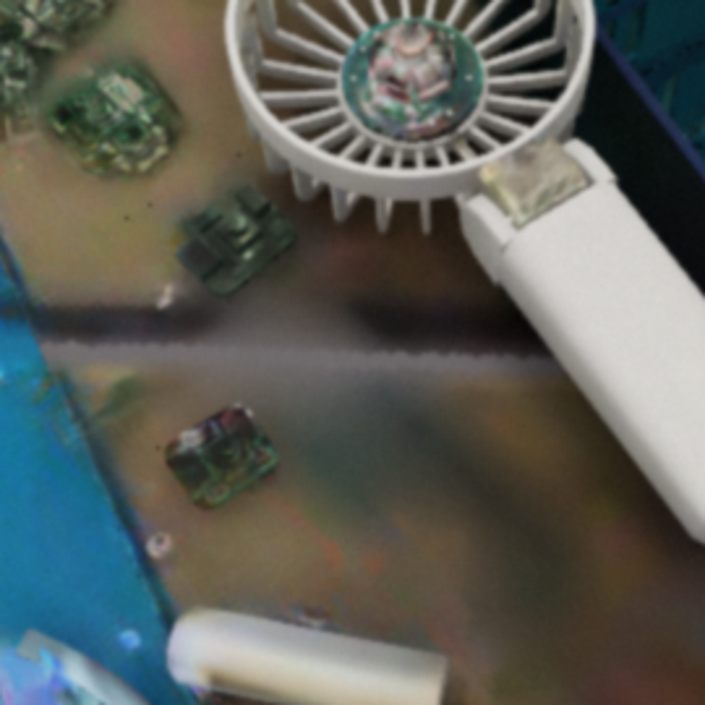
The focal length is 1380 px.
Input: distance camera the white fan at (416, 108)
Output: 9.9 inches
Input: What's the depth to the spot at pixel (317, 434)?
Output: 9.1 inches
Input: I want to know how far the spot at pixel (661, 601) is from the camera.
Output: 8.5 inches
Input: Need depth of the spot at pixel (126, 510) from the camera.
Output: 9.0 inches
Input: In this picture, how far from the camera is the spot at pixel (285, 171)?
Output: 10.0 inches
Input: Determine whether the spot at pixel (353, 432) is positioned at a distance of less than 7 inches from the camera. Write 1 for yes and 0 for no.
Output: 0
